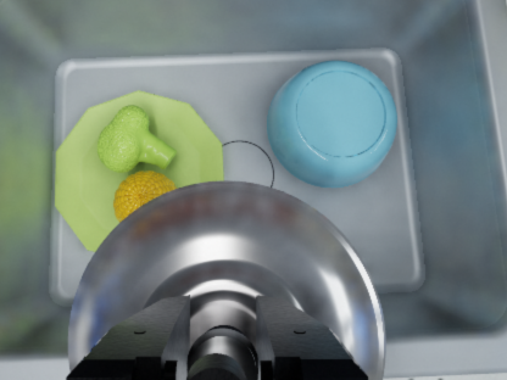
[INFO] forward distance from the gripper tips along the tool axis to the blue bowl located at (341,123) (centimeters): 10.9
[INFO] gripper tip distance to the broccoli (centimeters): 13.8
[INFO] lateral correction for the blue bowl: right
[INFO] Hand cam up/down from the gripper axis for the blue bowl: up
